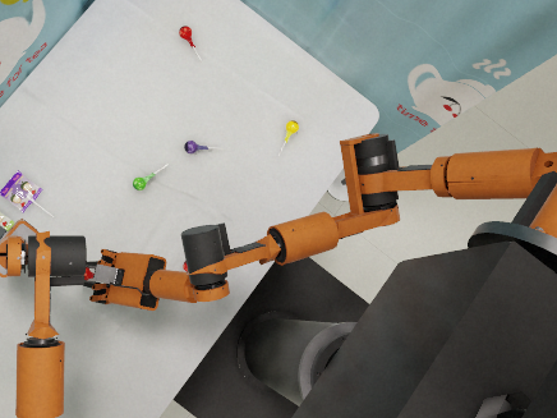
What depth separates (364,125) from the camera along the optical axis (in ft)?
4.438

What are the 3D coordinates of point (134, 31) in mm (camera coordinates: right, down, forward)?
(-287, -354, 1287)

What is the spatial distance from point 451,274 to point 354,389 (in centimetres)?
15.4

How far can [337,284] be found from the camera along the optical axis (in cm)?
163.4

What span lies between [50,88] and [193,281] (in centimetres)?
57.6

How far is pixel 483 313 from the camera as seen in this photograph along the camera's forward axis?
0.581 metres

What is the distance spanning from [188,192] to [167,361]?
0.320m

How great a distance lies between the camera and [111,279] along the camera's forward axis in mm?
1030

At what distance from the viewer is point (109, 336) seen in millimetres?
1191

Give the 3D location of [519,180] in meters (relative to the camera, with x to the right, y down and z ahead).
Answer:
(0.308, -0.036, 0.862)

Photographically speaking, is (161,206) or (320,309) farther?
(320,309)

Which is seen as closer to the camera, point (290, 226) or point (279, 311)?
point (290, 226)

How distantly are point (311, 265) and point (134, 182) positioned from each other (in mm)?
571

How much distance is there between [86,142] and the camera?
1235 millimetres

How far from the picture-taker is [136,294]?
3.252ft

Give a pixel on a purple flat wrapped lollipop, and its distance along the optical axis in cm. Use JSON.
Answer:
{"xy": [13, 189], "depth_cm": 118.7}

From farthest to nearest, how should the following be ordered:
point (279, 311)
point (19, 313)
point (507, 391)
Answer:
point (279, 311) → point (19, 313) → point (507, 391)

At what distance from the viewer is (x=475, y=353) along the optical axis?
1.883 feet
